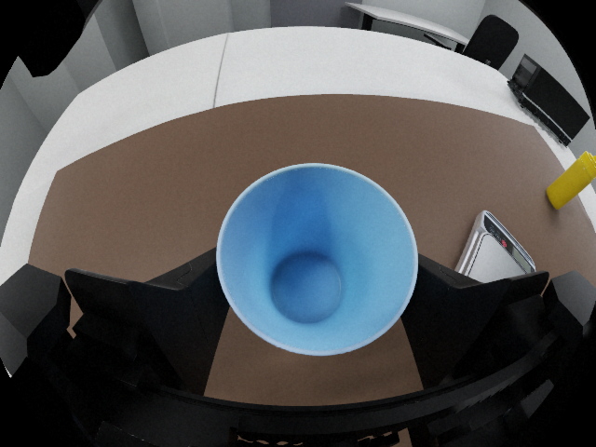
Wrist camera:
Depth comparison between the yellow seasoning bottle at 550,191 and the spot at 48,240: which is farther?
The yellow seasoning bottle at 550,191.
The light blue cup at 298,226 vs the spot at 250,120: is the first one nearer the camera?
Yes.
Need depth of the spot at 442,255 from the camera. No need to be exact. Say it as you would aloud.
Twenty-five centimetres.
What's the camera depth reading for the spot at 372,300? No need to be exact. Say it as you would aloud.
Ten centimetres.
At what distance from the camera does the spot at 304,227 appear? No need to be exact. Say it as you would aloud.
Thirteen centimetres.
